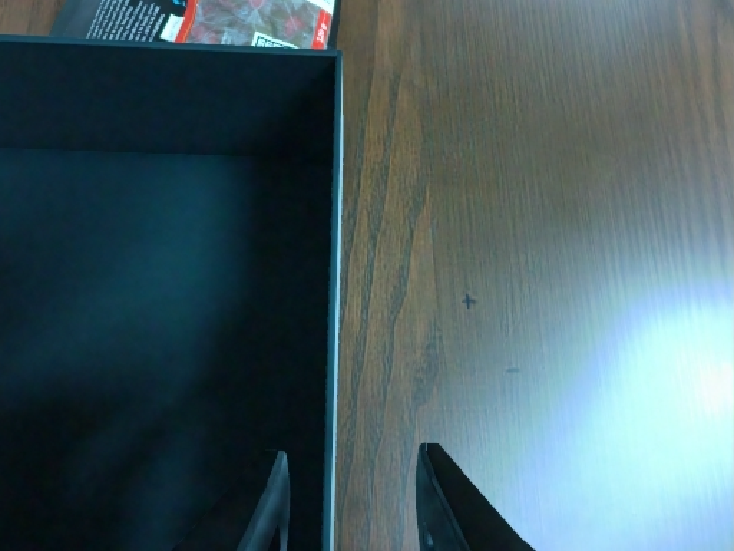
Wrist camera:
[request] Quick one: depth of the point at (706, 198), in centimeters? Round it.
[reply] approximately 24 cm
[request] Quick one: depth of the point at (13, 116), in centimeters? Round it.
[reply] approximately 19 cm
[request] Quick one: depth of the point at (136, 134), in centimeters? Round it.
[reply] approximately 20 cm
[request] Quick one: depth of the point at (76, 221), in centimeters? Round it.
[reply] approximately 21 cm
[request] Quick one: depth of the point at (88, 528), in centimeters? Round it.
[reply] approximately 19 cm
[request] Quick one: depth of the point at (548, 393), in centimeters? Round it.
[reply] approximately 21 cm
